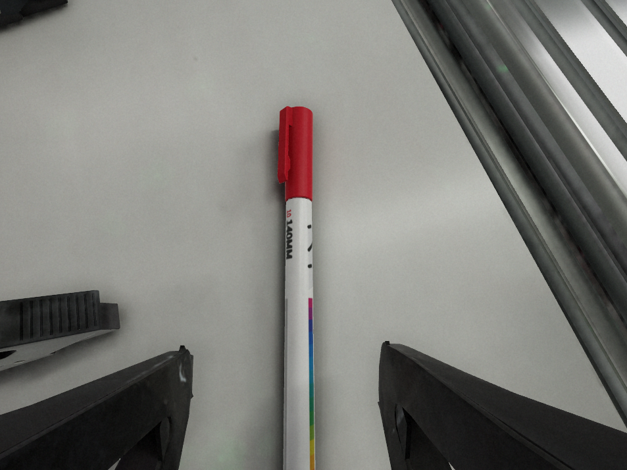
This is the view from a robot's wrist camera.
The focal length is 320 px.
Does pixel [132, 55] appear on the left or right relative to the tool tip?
Left
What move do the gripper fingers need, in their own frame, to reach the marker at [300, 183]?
0.005m to the right, then 0.040m up, then 0.058m forward
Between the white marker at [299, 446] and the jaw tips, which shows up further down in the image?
The white marker at [299, 446]
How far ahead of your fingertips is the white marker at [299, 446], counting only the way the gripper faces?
0.019m
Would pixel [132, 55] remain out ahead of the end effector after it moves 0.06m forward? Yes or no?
Yes
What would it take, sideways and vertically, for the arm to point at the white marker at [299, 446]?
0.004m to the right, then 0.038m down
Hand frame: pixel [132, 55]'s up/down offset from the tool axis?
0.099m up
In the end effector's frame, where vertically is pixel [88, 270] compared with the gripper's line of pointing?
0.006m up
